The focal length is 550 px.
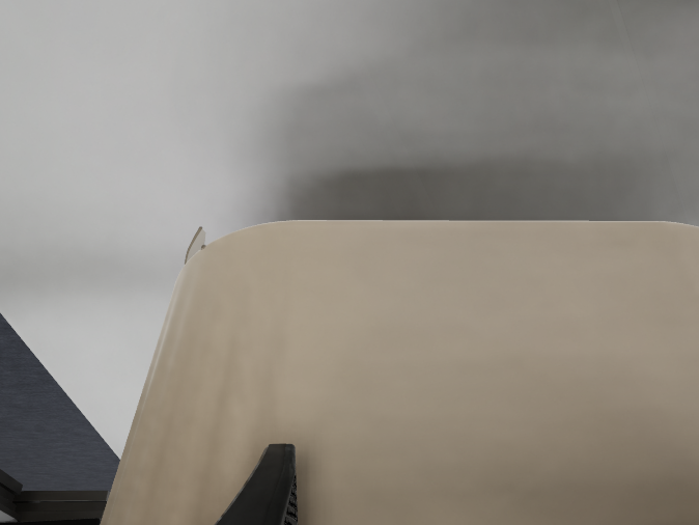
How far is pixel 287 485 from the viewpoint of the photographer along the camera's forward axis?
0.314ft

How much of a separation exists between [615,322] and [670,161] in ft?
0.471

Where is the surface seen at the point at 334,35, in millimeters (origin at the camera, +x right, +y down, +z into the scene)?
(-6, -84, 206)

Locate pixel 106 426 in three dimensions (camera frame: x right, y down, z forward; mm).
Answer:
(-223, 151, 501)

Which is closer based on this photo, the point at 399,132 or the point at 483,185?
the point at 399,132

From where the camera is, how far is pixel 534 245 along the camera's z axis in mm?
177

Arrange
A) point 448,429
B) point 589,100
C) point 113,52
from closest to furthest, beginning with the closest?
point 448,429 → point 113,52 → point 589,100

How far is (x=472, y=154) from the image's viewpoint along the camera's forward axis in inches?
10.00

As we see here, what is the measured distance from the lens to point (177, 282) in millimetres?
198

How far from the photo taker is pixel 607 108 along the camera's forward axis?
0.236m

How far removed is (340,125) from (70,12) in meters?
0.109

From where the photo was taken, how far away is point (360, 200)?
0.276 meters

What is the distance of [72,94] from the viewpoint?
22.2cm

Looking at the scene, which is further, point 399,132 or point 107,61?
point 399,132

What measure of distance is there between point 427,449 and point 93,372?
0.357 meters

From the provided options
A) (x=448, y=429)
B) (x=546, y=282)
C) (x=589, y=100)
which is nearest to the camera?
(x=448, y=429)

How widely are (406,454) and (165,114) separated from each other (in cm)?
17.3

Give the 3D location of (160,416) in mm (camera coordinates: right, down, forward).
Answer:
(-52, 42, 150)

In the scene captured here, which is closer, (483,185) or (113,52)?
(113,52)

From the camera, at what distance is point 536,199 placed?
0.917 ft

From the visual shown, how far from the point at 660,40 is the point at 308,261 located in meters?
0.160

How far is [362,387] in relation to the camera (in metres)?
0.143

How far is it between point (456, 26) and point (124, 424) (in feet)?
1.469
